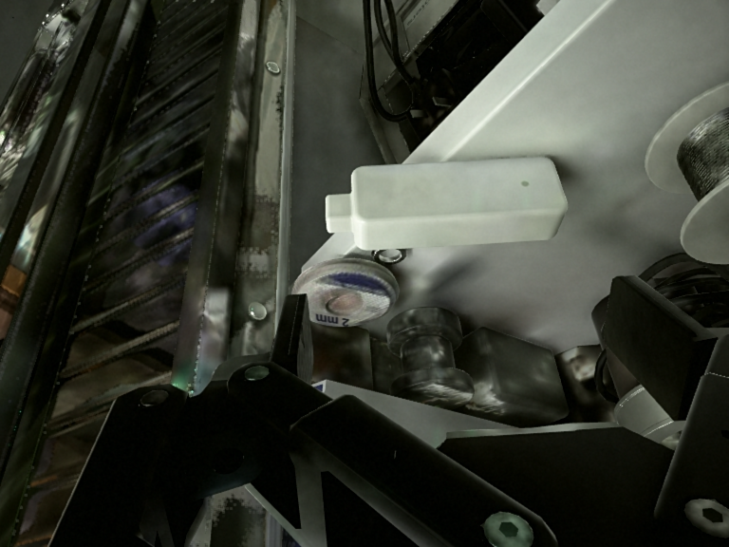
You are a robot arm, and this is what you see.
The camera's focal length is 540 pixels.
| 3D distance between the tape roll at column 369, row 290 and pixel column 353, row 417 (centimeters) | 14.4 |
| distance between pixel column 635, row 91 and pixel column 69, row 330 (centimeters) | 30.3 |
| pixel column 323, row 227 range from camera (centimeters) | 35.6 |
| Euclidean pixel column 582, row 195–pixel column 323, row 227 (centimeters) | 18.5 |
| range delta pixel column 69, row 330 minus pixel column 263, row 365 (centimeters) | 20.2 |
